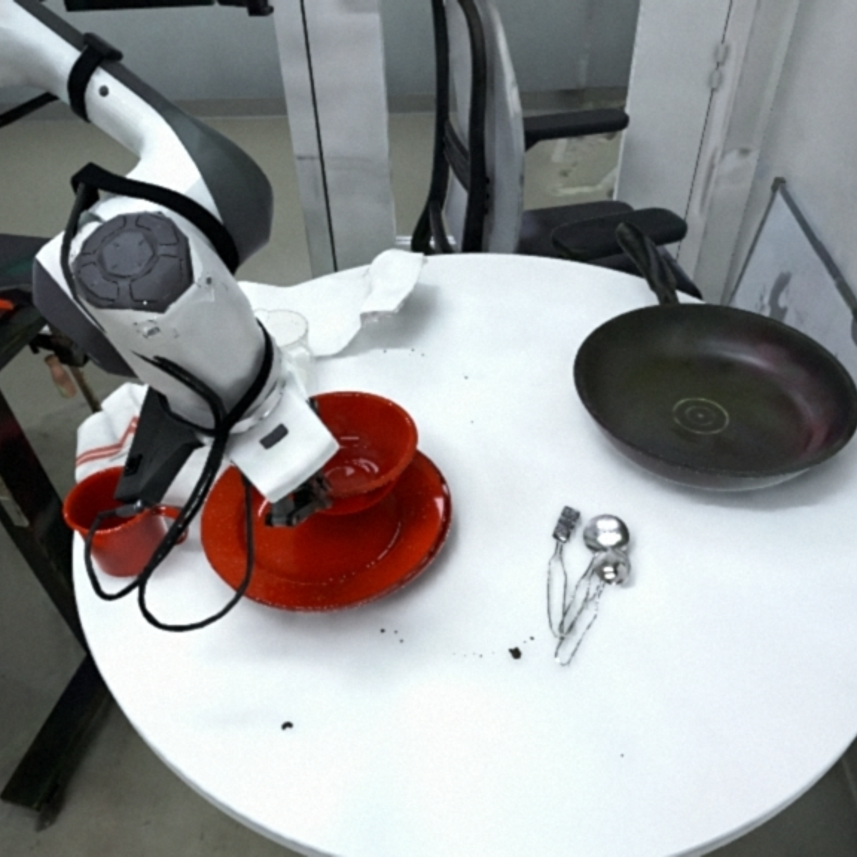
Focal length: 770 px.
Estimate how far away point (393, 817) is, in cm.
61.6
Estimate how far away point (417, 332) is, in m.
1.096
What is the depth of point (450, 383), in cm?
101.0
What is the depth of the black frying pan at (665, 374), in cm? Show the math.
Actual size ≈ 30.1 cm
Edges: (602, 323), (819, 463)
Size in pixels = √((819 - 602)² + (463 - 323)²) = 258 px
Distance = focal length × actual size / size in pixels = 770 × 30.1 / 258 = 89.8 cm
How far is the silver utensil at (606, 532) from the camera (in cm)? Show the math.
Actual size ≈ 4.5 cm
Edges: (583, 536), (627, 530)
Size in pixels = √((627 - 583)² + (536 - 530)²) = 44 px
Distance = focal length × actual size / size in pixels = 770 × 4.5 / 44 = 78.8 cm
